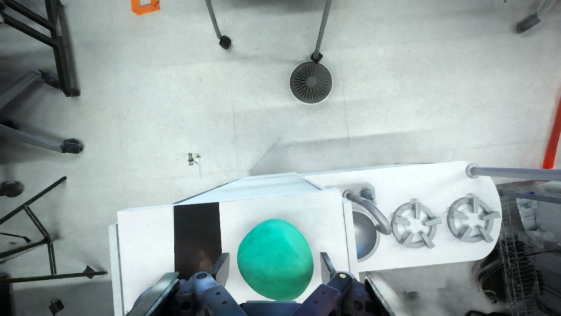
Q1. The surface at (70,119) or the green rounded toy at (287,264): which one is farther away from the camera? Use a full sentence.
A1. Between the surface at (70,119) and the green rounded toy at (287,264), the greater distance from the camera belongs to the surface at (70,119).

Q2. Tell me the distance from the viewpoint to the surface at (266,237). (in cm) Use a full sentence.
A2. Relative to the camera, the surface at (266,237) sits at a depth of 15.4 centimetres.

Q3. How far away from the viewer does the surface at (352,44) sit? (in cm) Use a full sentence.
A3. From the viewpoint of this photo, the surface at (352,44) is 104.0 centimetres away.

